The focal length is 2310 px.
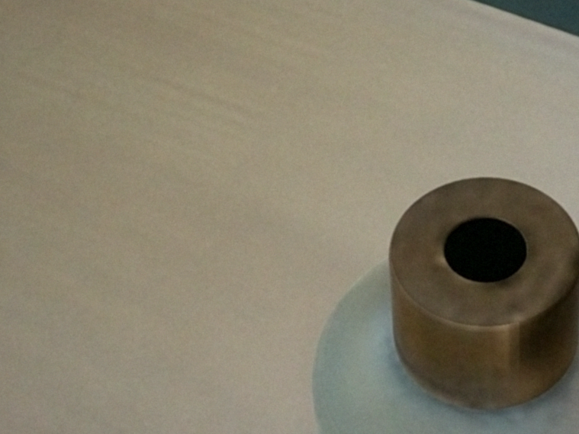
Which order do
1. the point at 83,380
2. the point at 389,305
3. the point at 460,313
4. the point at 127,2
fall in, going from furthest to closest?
1. the point at 127,2
2. the point at 83,380
3. the point at 389,305
4. the point at 460,313

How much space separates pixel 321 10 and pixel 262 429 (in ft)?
0.430

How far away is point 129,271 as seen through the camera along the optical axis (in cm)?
55.2

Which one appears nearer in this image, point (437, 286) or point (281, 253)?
point (437, 286)

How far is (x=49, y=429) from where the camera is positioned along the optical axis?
52.5cm

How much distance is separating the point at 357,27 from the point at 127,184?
0.076 metres

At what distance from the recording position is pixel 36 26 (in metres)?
0.605

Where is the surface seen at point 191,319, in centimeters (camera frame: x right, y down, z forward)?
(-2.3, 2.4, 54.2)

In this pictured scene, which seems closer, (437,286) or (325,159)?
(437,286)

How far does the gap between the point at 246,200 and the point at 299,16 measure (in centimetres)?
6.3

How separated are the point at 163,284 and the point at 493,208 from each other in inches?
5.76

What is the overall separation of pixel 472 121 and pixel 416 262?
0.543ft

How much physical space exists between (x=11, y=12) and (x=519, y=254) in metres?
0.235

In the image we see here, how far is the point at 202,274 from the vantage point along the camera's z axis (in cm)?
55.0

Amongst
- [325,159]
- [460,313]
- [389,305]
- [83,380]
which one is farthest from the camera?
[325,159]

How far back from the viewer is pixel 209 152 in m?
0.574

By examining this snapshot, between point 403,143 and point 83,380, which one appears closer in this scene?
point 83,380

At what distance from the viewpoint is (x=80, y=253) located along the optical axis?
0.556m

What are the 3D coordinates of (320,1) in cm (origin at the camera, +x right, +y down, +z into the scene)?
(0.8, -5.7, 60.4)

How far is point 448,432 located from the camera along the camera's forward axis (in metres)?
0.425

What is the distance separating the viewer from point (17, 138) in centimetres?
58.1

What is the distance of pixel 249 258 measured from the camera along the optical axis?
0.552 m

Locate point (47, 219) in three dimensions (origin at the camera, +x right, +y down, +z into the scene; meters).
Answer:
(-0.059, 0.001, 0.564)
